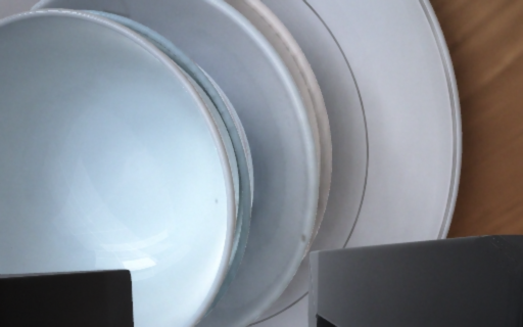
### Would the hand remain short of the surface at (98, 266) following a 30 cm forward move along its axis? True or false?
false

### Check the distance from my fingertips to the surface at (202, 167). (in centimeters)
roughly 11.4 cm

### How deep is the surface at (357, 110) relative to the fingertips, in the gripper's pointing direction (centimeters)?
roughly 13.4 cm

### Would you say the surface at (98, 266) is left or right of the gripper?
left

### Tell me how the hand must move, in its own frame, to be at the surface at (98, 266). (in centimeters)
5.7 cm left, 4.2 cm down and 11.9 cm forward

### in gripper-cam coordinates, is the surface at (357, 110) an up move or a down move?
up

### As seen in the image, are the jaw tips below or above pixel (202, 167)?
below

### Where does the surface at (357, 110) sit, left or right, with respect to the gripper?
right

